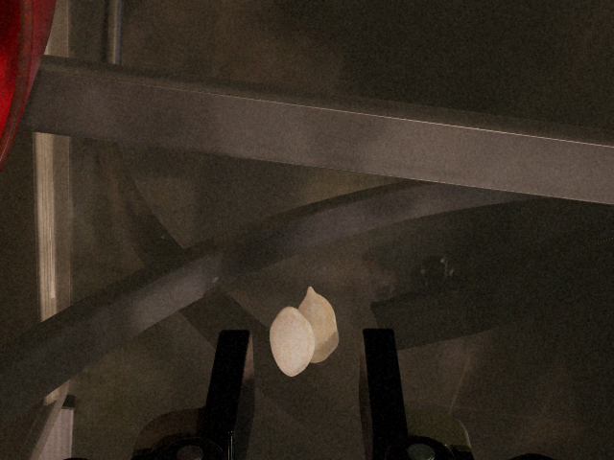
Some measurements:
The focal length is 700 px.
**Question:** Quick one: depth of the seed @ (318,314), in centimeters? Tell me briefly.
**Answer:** From the lens, the seed @ (318,314) is about 17.2 cm away.

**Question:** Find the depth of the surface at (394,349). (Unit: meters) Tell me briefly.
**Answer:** The range from the camera to the surface at (394,349) is 0.153 m.

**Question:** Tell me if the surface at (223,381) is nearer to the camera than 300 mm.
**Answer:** yes

